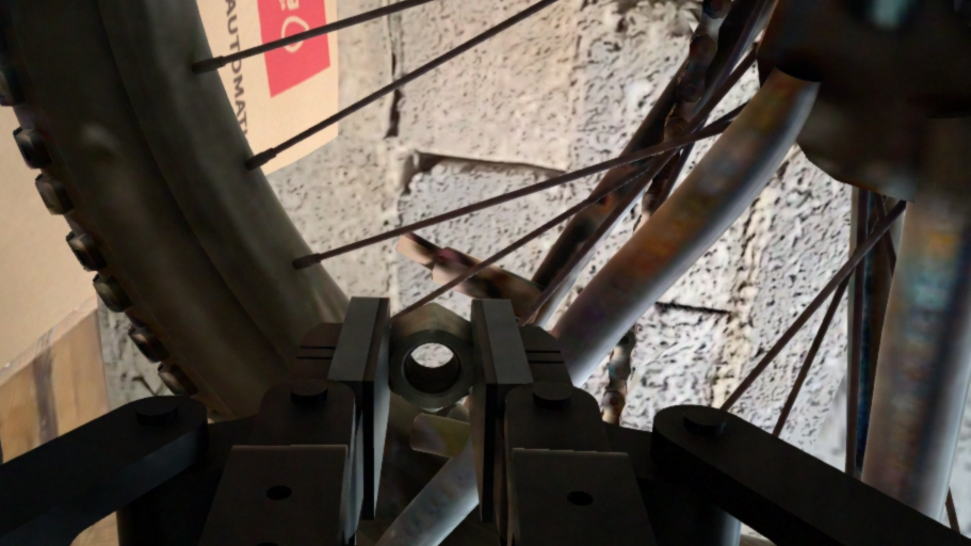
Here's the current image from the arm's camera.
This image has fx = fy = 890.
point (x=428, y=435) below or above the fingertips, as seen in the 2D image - Below
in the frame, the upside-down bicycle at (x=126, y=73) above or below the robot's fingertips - Above
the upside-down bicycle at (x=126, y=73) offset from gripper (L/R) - 3.4 in left
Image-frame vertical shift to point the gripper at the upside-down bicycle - Up
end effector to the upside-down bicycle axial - 4.2 in
